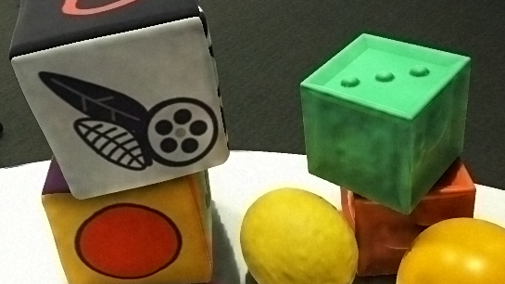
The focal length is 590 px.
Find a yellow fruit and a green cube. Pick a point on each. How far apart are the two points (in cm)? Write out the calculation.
Yellow fruit: at (439, 277), depth ≈ 23.6 cm
Green cube: at (389, 152), depth ≈ 25.2 cm
Difference across the image ≈ 5.0 cm
Depth difference = 25.2 − 23.6 = 1.6 cm
Straight-line distance = √(difference across the image² + depth difference²) = √(5.0² + 1.6²) = 5.2 cm
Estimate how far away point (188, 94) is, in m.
0.246
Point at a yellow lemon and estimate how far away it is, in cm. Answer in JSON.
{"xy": [290, 228], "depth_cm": 26.9}
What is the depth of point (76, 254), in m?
0.302
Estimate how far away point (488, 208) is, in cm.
32.3
